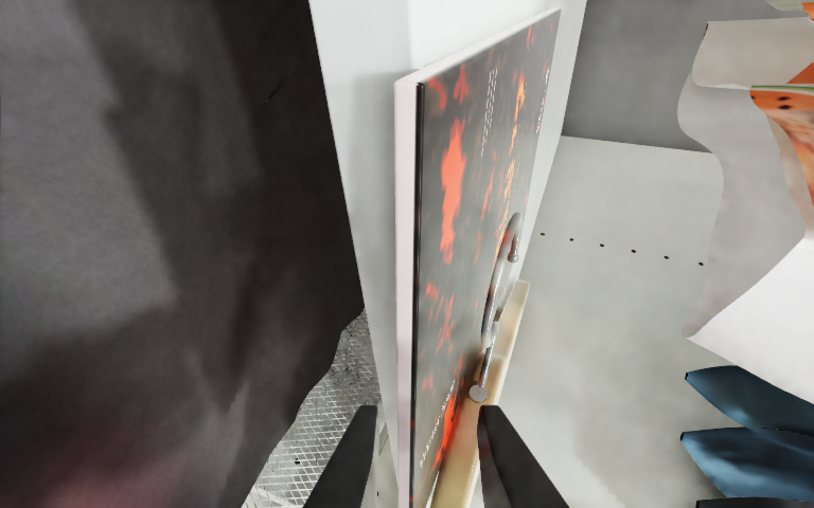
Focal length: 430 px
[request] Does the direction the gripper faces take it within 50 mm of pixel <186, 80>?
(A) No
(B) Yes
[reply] A
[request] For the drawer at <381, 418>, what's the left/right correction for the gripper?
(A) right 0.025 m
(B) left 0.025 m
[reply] B
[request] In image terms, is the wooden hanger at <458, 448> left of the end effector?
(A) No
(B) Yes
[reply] A
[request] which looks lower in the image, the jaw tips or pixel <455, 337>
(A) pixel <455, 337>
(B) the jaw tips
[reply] B
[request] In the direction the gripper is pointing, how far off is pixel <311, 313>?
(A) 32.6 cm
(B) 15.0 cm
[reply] B
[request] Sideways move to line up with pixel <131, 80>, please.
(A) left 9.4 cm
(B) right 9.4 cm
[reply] A
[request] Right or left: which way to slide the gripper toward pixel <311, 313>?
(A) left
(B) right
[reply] A
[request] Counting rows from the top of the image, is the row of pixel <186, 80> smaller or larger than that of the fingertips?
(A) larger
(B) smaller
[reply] B
